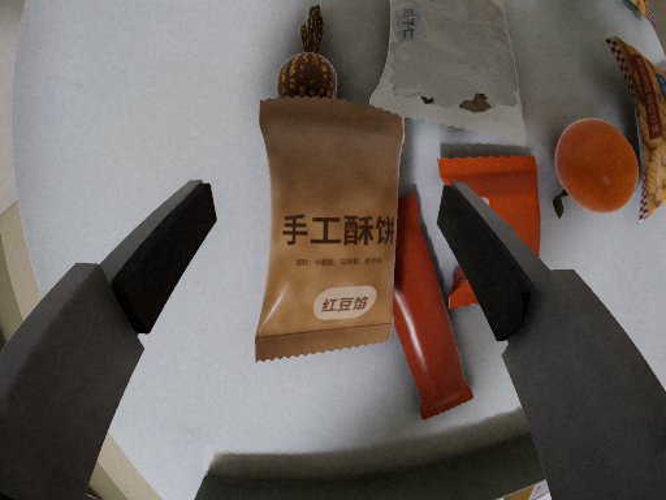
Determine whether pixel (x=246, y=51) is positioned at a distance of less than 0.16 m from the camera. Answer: yes
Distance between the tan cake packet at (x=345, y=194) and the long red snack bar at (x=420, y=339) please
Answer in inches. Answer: approximately 3.0 in
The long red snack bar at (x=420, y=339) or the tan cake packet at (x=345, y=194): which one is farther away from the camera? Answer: the long red snack bar
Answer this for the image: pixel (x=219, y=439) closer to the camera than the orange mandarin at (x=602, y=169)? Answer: no
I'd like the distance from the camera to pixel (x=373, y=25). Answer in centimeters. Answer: approximately 11.5 cm
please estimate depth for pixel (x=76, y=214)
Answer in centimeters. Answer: approximately 12.8 cm
